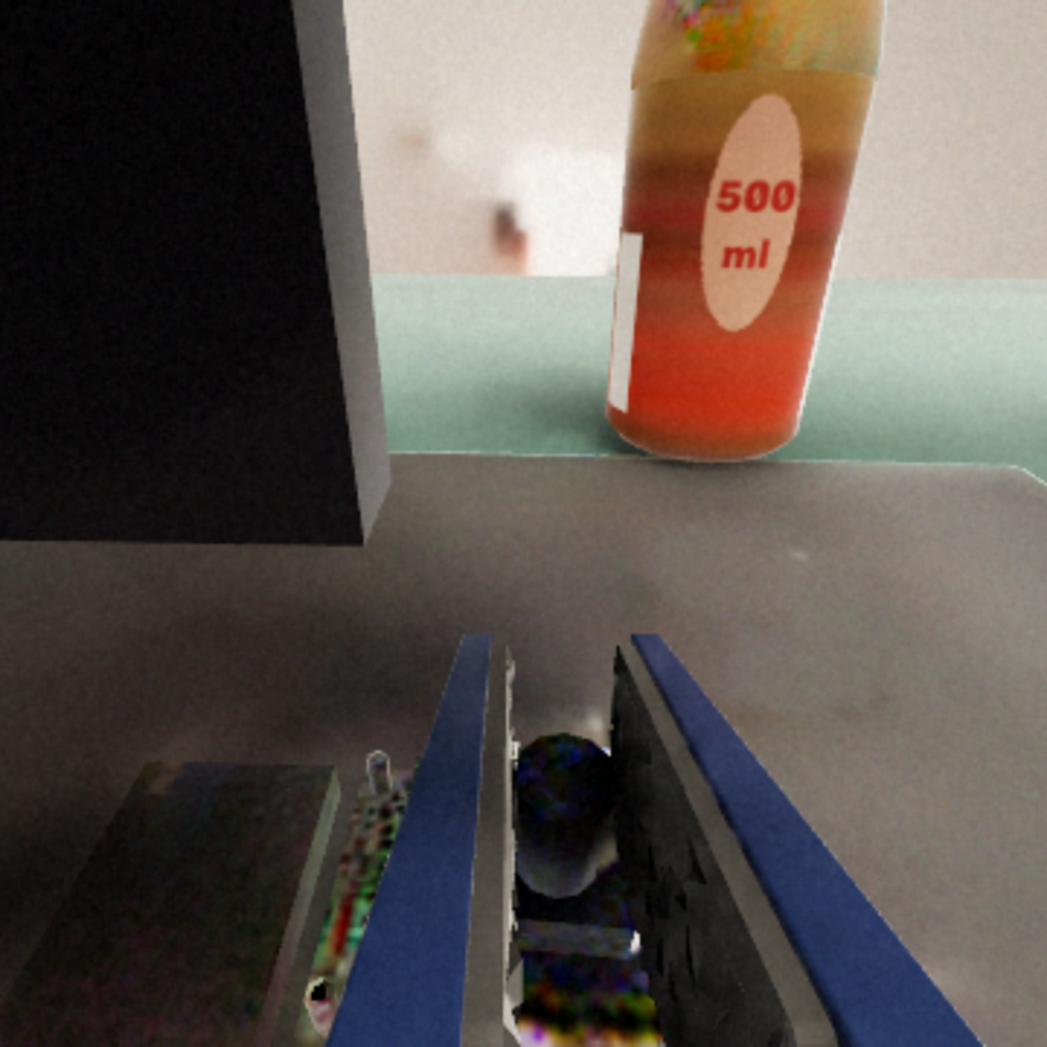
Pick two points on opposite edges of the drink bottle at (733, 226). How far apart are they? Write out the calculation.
Actual span ≈ 6.9 cm
Edges: (619, 218), (842, 235)
Span in pixels = √((842 - 619)² + (235 - 218)²) = 224 px
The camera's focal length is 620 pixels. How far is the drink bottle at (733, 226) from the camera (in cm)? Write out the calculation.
Depth = focal length · actual span / span in pixels = 620 · 6.9 / 224 = 19.1 cm
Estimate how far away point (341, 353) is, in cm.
15.1
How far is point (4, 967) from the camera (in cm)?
8.7
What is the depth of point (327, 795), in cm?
10.1
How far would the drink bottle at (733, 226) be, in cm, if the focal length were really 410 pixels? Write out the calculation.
Depth = focal length · actual span / span in pixels = 410 · 6.9 / 224 = 12.6 cm
